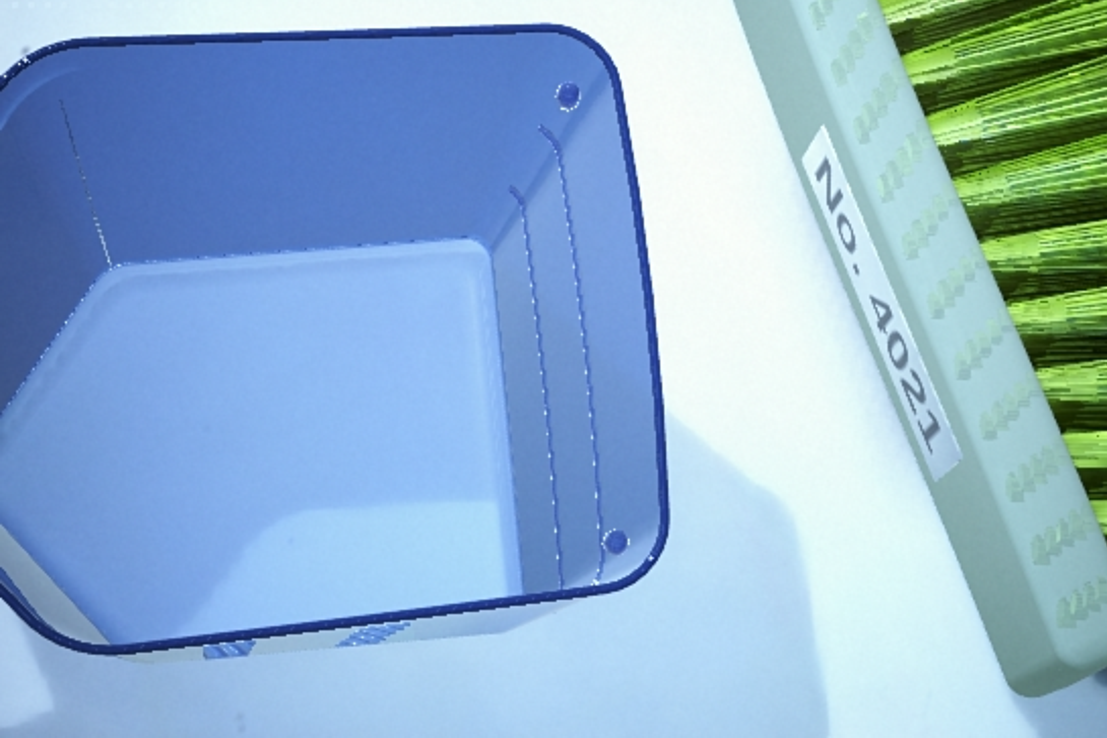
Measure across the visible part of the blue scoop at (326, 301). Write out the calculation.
Actual span ≈ 6.7 cm
Edges: (318, 30), (338, 648)
Span in the image = √((338 - 318)² + (648 - 30)²) = 618 px
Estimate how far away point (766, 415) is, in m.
0.378
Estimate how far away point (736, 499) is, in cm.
37.5
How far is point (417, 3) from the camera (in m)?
0.389
